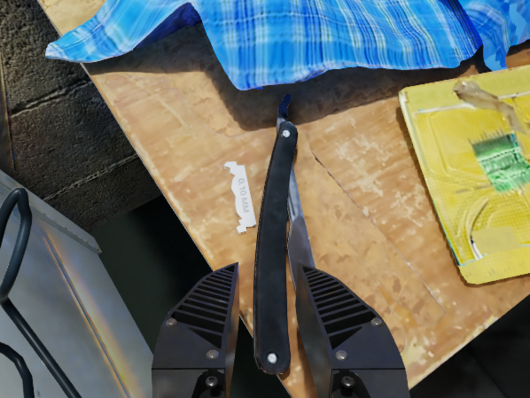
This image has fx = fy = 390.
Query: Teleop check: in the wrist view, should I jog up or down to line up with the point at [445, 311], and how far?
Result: down by 3.1 centimetres
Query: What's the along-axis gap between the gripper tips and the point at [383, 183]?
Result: 7.3 centimetres
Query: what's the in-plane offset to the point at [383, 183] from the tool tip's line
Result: right by 7.2 centimetres / up by 2.4 centimetres
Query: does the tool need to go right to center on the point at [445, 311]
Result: yes
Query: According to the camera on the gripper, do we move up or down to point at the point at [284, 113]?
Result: up
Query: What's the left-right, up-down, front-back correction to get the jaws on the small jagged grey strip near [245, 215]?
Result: left by 1.0 centimetres / up by 1.0 centimetres / forward by 5.7 centimetres
